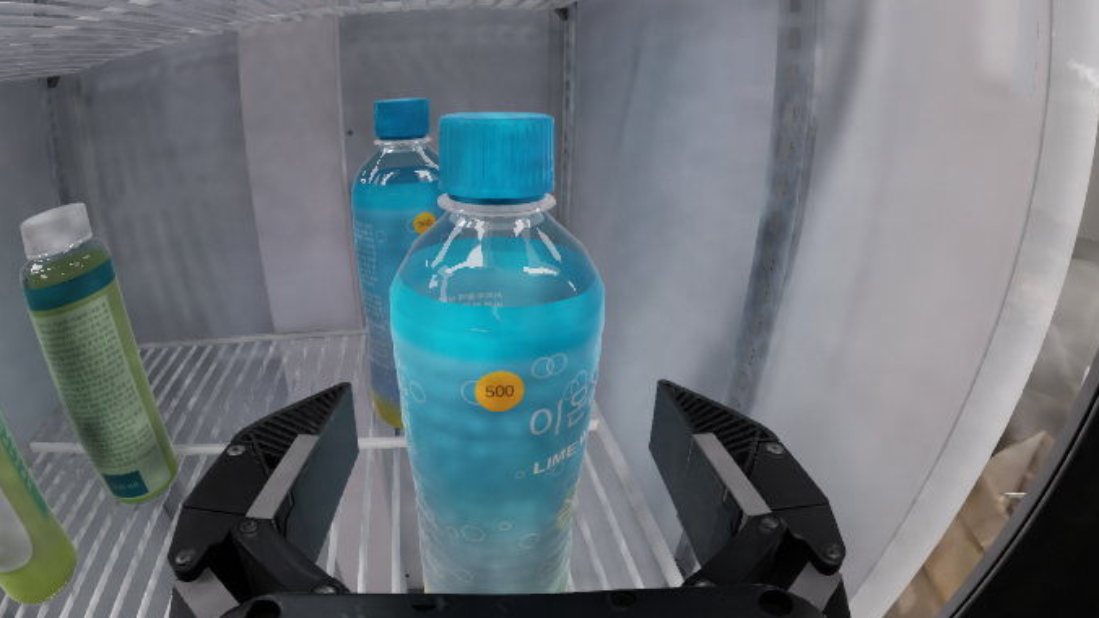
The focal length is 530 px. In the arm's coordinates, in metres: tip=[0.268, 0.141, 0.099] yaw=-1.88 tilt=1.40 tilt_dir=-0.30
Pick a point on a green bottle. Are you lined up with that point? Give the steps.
Green bottle: at (70, 282)
Spot straight below the gripper: (501, 573)
Error right in the image: about -0.211 m
Error up in the image: about 0.032 m
Image right, in the arm's axes = (cos(yaw), sin(yaw)) = (cos(-1.88), sin(-1.88)) = (-0.304, -0.953)
Image up, in the arm's axes = (-sin(yaw), cos(yaw)) = (0.953, -0.304)
Move = error right * image right + error up * image up = -0.211 * (-0.304, -0.953) + 0.032 * (0.953, -0.304) = (0.095, 0.191) m
Target = tip + move = (0.268, 0.141) + (0.095, 0.191) = (0.363, 0.332) m
Length of the move = sqrt(0.095^2 + 0.191^2) = 0.213 m
Lined up (within 0.02 m)? 0.213 >= 0.02, so no
